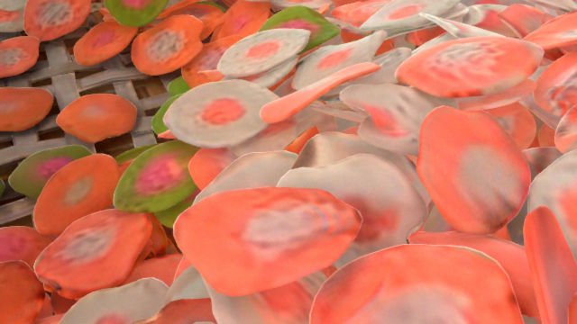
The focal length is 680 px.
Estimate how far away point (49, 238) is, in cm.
43.1
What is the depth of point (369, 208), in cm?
30.1
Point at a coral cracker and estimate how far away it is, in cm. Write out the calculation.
Position in the image: (474, 72)
Opposite edges: (394, 72), (540, 61)
Span in the image = √((540 − 394)² + (72 − 61)²) = 146 px
Physical span ≈ 7.2 cm
Depth = focal length × physical span / span in the image = 680 × 7.2 / 146 = 33.5 cm
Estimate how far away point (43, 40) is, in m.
0.620
